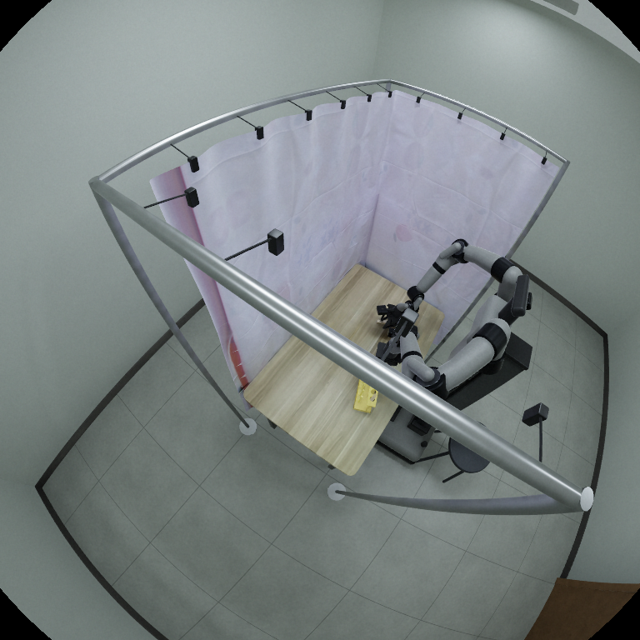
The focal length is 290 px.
- the surface at x=53, y=318 camera distance: 1.11 m
- the surface at x=123, y=273 camera distance: 1.45 m
- the surface at x=242, y=297 camera distance: 0.23 m
